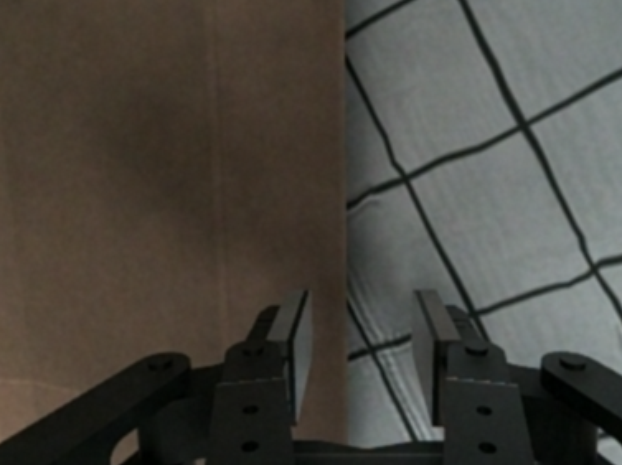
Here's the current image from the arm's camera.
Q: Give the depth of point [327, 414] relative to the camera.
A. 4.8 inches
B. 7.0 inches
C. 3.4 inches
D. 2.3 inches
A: B
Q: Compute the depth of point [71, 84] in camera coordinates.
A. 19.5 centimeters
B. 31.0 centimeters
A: A
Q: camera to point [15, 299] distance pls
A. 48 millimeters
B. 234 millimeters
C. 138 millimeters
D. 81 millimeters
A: B
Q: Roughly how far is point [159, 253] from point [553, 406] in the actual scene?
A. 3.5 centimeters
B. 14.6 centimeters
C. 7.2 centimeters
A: B
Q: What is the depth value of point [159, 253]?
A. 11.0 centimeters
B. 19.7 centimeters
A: B
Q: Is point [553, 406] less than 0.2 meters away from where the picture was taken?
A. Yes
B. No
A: A
